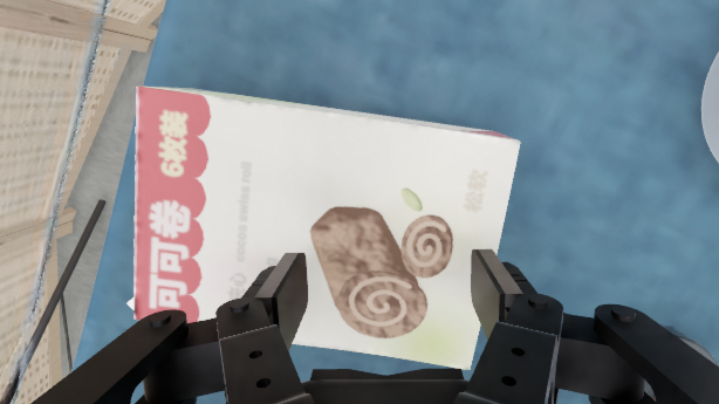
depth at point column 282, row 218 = 16.4 cm.
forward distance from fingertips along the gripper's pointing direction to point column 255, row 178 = 1.7 cm.
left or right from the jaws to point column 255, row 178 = Left.
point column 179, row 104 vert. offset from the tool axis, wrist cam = Up by 6.3 cm.
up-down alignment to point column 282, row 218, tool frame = Up by 1.7 cm.
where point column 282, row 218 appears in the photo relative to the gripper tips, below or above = Above.
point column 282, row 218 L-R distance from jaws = Left by 4.3 cm.
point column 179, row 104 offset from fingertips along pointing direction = 1.7 cm.
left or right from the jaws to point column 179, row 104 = Left.
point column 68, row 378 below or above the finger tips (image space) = Below.
